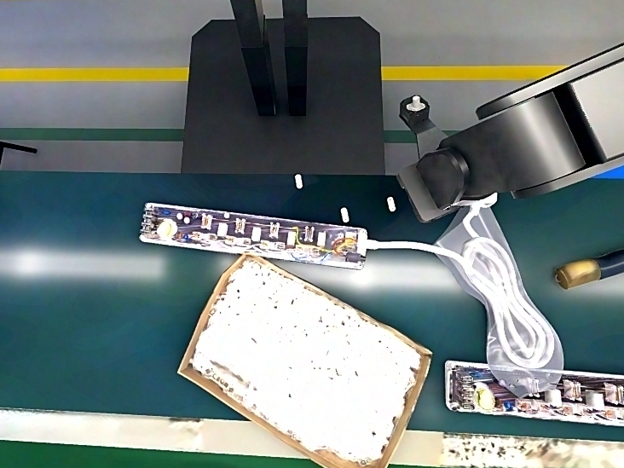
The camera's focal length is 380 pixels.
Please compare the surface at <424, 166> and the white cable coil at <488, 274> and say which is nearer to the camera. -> surface at <424, 166>
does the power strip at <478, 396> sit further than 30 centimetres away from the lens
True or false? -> true
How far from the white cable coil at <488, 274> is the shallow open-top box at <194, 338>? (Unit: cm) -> 41.8
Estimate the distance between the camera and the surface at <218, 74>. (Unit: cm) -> 113.6
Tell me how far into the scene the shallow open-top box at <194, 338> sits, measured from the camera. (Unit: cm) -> 52.9
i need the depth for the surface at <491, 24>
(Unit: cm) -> 144.0
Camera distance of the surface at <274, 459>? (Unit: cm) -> 55.0
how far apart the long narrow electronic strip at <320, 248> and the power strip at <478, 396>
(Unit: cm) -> 27.5
